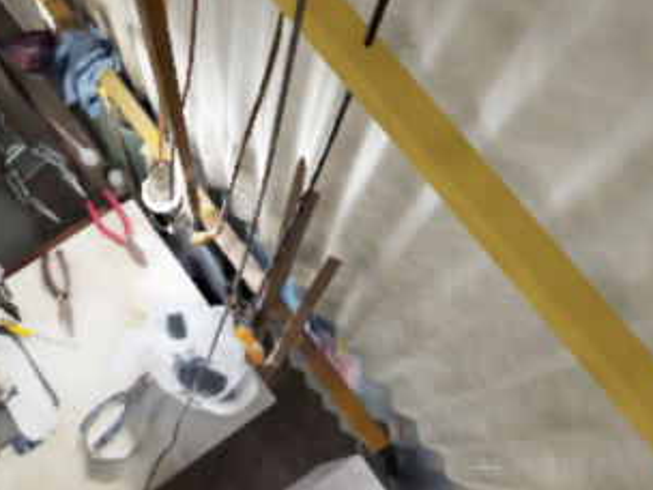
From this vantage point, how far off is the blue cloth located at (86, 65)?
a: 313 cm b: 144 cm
b
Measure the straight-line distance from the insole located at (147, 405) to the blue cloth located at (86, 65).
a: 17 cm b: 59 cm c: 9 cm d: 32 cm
b
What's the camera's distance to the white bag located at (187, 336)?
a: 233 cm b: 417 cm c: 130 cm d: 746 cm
c
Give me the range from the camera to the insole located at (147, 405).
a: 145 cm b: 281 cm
a
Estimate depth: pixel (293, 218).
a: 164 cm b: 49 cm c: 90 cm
c
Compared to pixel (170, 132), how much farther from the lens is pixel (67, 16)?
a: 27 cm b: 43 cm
b
